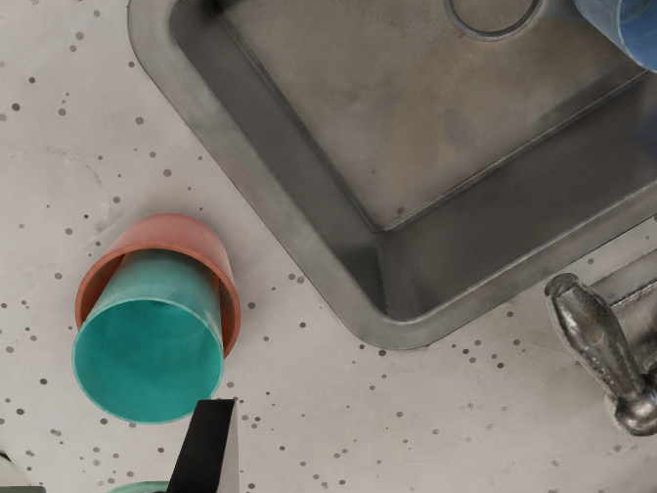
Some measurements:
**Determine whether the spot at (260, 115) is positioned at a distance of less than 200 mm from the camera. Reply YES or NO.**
NO

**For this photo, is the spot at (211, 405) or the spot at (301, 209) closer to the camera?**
spot at (211, 405)

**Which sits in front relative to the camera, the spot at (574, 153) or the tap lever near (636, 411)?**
tap lever near (636, 411)

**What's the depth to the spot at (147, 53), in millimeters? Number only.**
284

